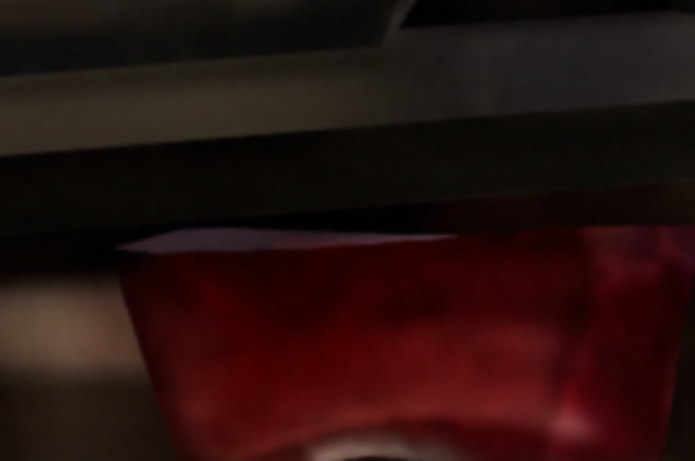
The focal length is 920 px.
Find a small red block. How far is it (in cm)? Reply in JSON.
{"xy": [246, 350], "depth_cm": 7.4}
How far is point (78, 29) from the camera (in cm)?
7.5
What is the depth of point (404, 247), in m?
0.076
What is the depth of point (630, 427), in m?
0.082
